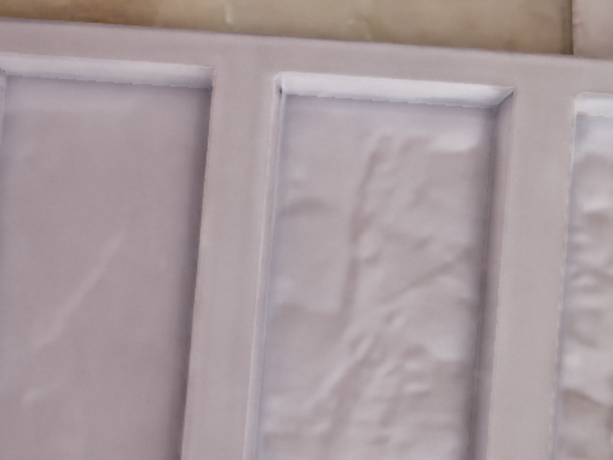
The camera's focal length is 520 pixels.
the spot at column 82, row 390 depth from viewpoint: 24.2cm
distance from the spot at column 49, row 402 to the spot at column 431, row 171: 20.9cm
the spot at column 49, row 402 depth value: 24.2cm
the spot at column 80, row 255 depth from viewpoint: 24.7cm
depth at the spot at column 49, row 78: 25.4cm
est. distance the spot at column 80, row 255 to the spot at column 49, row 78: 8.6cm
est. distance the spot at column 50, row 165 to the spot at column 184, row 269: 8.1cm
